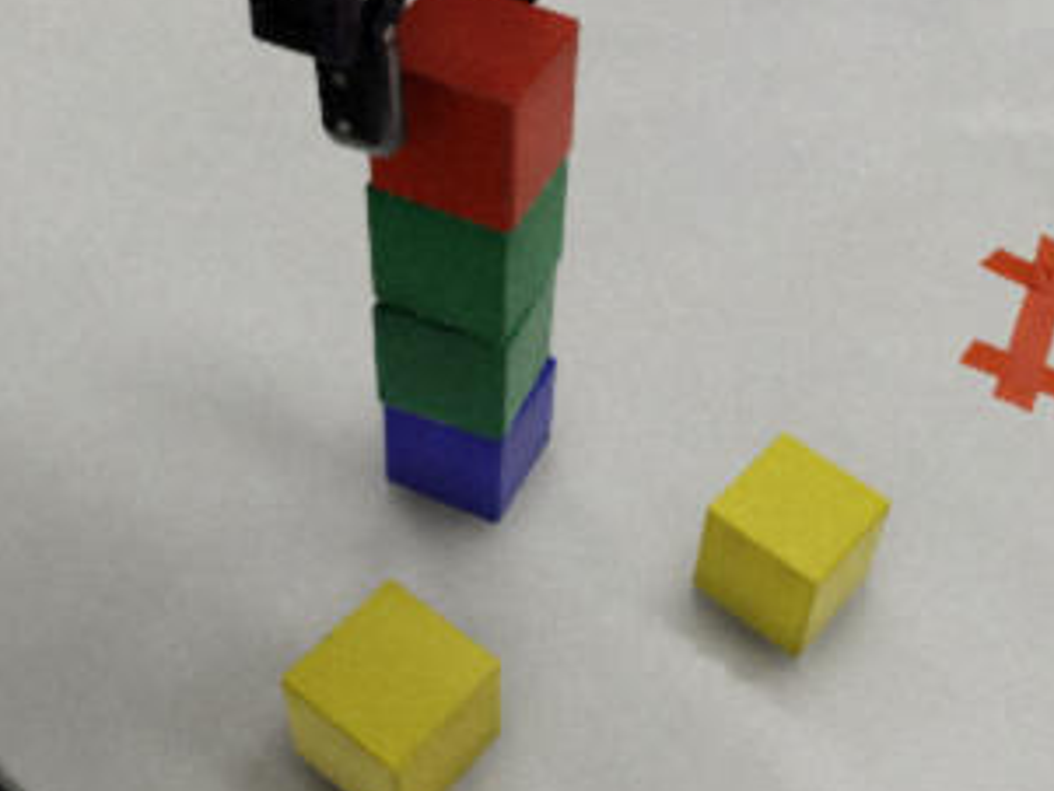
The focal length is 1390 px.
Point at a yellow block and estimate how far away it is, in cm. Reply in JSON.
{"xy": [397, 722], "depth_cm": 42.6}
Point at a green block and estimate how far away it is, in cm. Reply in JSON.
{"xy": [488, 407], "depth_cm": 48.9}
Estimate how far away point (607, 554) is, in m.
0.54
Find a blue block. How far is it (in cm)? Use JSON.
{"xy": [425, 446], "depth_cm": 52.0}
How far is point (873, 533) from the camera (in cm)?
50.6
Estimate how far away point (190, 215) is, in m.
0.64
